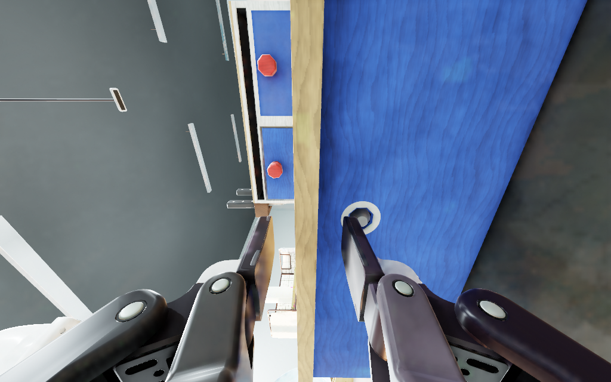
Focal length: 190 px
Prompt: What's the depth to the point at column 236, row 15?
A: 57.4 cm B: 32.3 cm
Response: B

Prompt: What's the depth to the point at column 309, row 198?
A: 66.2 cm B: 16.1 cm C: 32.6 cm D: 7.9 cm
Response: D

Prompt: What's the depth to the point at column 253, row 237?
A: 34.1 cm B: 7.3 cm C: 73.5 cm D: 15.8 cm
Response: B

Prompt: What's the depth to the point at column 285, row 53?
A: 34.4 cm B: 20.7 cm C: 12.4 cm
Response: A

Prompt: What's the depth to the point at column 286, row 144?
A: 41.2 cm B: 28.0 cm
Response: A

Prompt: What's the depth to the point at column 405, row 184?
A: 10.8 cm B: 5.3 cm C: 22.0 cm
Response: A

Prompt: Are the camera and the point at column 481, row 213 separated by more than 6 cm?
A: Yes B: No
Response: A

